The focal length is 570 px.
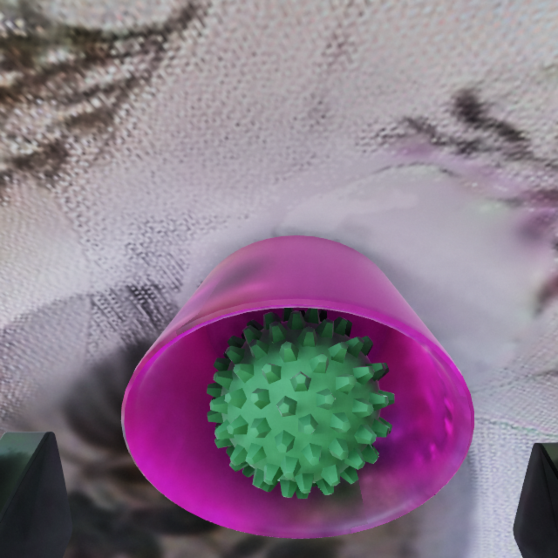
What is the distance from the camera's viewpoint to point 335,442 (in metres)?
0.098

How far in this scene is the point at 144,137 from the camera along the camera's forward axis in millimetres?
98

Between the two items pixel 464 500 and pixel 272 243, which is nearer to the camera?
pixel 272 243

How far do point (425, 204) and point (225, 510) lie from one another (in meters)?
0.071

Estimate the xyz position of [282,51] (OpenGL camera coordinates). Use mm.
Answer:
(1, 33, -84)

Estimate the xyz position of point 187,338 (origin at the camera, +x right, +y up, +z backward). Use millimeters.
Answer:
(-18, -12, -116)

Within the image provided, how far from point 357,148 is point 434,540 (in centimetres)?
11.7

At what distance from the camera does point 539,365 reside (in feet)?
0.421

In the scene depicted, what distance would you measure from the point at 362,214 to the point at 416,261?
1.6 centimetres

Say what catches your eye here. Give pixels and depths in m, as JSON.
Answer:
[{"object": "green spiky ball", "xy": [294, 415], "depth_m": 0.097}]

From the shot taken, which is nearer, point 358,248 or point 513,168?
point 513,168

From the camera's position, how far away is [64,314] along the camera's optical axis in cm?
12.7

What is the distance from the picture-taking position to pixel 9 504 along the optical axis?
0.076 meters

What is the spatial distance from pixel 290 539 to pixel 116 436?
5.8cm

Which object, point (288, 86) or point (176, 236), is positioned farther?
point (176, 236)

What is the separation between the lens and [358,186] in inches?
4.13

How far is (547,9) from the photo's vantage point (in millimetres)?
73

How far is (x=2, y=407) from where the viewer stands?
14.0 cm
